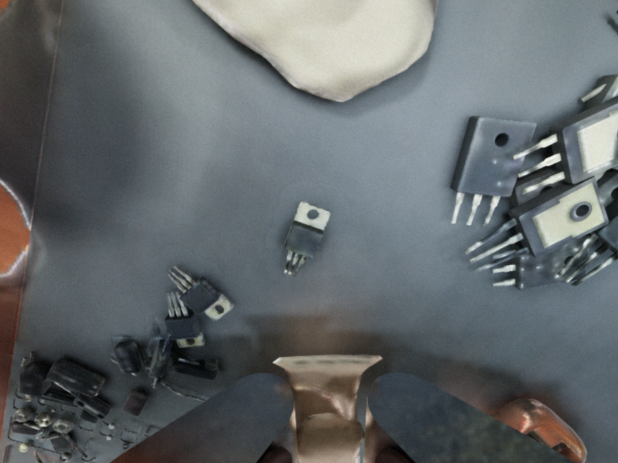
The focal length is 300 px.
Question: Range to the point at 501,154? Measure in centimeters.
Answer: 8

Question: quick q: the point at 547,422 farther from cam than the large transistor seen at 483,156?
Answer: yes

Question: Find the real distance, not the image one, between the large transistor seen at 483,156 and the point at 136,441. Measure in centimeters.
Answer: 18

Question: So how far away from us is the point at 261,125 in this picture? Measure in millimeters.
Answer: 84

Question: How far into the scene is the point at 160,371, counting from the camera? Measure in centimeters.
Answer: 11

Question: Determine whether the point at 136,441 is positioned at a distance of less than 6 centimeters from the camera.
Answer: no

